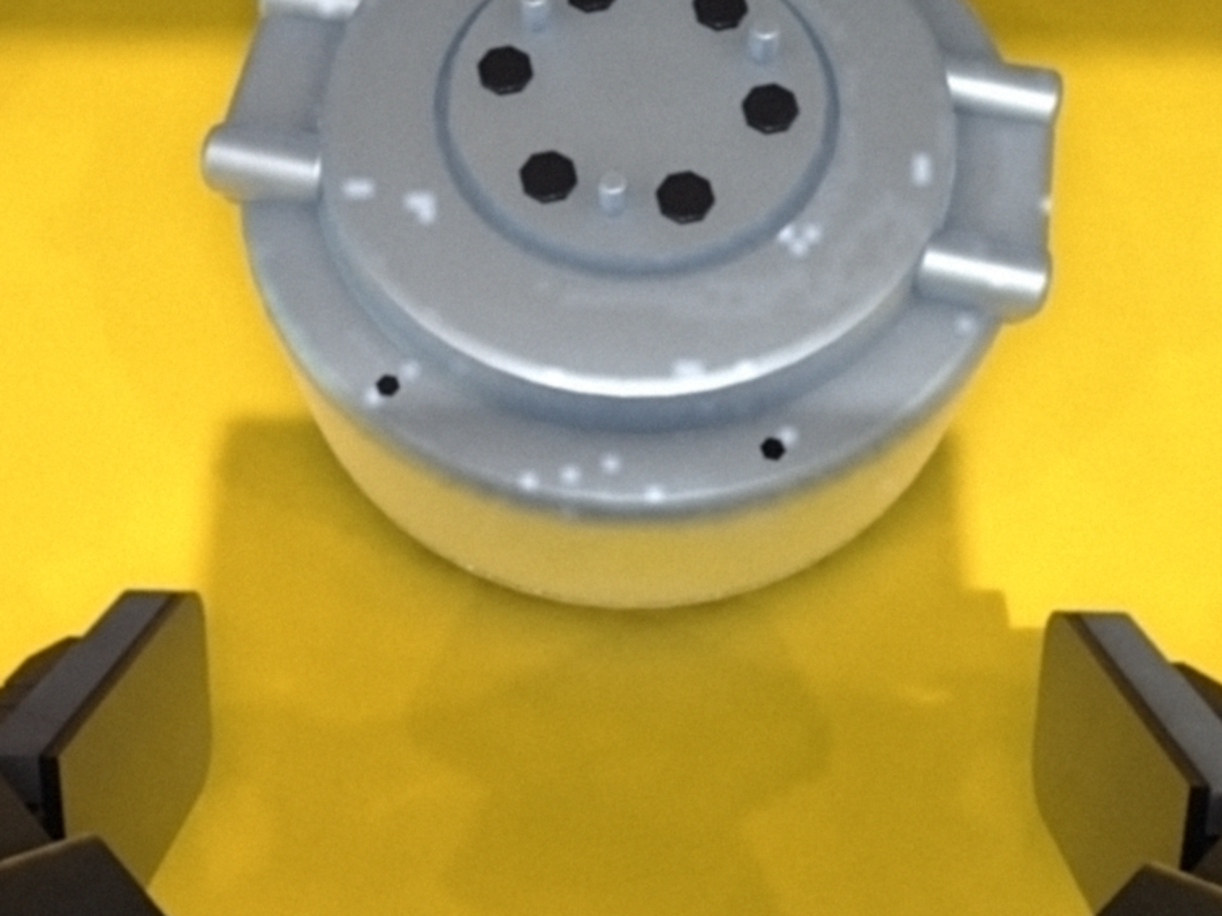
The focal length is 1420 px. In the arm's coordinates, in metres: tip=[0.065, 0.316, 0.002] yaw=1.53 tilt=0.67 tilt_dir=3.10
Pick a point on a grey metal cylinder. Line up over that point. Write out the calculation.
Grey metal cylinder: at (719, 156)
Where the gripper would land: (618, 713)
Gap right in the image ≈ 0.010 m
Gap up in the image ≈ 0.051 m
Image right, in the arm's axes = (cos(yaw), sin(yaw)) = (cos(1.53), sin(1.53)) = (0.041, 0.999)
Image up, in the arm's axes = (-sin(yaw), cos(yaw)) = (-0.999, 0.041)
Move = gap right × image right + gap up × image up = 0.010 × (0.041, 0.999) + 0.051 × (-0.999, 0.041) = (-0.051, 0.012) m
Target = tip + move = (0.065, 0.316) + (-0.051, 0.012) = (0.014, 0.328) m
Distance to move = √((-0.051)² + 0.012²) = 0.052 m
Lined up before moving (within 0.02 m)? 0.052 ≥ 0.02, so no
